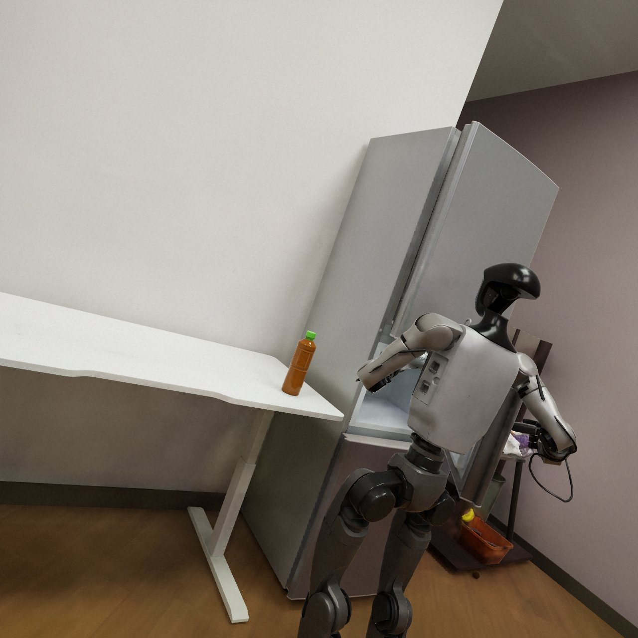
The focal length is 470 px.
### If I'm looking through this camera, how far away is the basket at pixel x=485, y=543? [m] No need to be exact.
2.3 metres

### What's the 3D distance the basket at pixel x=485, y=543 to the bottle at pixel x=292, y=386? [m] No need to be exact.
1.5 metres

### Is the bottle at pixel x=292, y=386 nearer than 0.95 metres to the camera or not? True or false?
false

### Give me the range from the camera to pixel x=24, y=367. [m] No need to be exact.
1.0 metres

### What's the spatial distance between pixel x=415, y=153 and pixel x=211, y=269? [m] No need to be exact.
0.9 metres

